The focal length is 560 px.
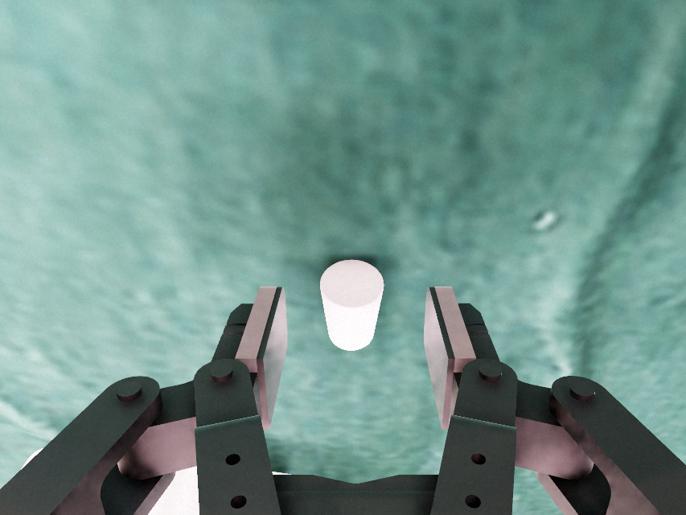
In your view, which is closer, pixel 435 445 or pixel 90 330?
pixel 90 330

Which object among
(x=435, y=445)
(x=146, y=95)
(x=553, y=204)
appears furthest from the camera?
(x=435, y=445)

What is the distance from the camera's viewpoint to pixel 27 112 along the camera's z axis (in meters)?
0.148

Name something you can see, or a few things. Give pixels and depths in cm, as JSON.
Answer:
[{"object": "white stopper", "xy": [355, 283], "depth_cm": 17.5}]

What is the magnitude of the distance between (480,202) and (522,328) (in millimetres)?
63

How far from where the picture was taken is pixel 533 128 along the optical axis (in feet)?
0.489

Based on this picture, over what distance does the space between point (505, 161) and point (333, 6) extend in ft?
0.207

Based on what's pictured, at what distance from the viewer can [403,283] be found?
19.0 cm

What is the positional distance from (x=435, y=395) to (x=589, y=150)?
79mm

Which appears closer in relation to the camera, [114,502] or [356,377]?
[114,502]

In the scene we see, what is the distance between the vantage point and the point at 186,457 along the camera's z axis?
12.4cm

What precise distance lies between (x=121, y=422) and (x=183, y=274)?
0.082 meters

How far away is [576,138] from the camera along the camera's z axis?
0.494 feet

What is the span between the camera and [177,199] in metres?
0.167

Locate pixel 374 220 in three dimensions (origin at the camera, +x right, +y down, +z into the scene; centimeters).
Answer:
(1.0, -1.1, 17.1)

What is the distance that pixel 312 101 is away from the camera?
145 mm

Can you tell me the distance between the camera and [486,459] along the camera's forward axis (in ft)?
0.311

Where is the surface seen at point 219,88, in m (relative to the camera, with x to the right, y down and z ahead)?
(-0.031, -0.043, 0.143)
